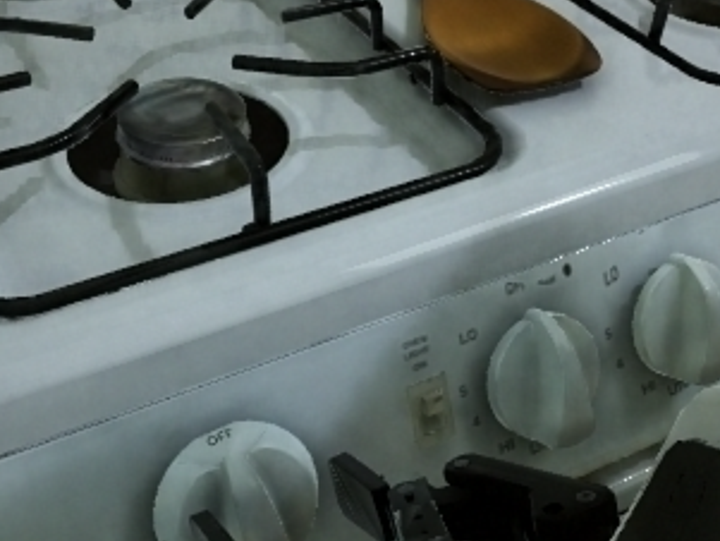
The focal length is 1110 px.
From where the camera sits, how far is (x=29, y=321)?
0.379 m

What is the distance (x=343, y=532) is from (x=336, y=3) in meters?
0.238

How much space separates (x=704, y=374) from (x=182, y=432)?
8.41 inches

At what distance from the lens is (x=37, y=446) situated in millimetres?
370

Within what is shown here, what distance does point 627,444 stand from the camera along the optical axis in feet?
1.563

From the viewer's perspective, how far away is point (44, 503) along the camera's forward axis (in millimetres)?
375

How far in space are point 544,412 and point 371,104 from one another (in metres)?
0.187

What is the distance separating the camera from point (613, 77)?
1.669ft

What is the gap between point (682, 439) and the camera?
196mm

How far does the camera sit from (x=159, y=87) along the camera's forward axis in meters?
0.520

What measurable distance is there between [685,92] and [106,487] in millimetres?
302

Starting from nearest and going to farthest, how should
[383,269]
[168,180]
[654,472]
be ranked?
1. [654,472]
2. [383,269]
3. [168,180]

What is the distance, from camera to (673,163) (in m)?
0.463

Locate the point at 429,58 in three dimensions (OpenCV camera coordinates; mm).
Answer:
(30, -91, 477)

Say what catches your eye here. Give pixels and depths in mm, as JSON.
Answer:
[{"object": "wooden spoon", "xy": [465, 15], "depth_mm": 544}, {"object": "knob", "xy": [548, 408], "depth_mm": 427}]

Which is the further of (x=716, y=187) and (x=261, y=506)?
(x=716, y=187)

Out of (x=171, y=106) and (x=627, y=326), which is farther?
(x=171, y=106)

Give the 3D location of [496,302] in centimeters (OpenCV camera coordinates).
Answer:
(5.4, 1.3, 43.8)
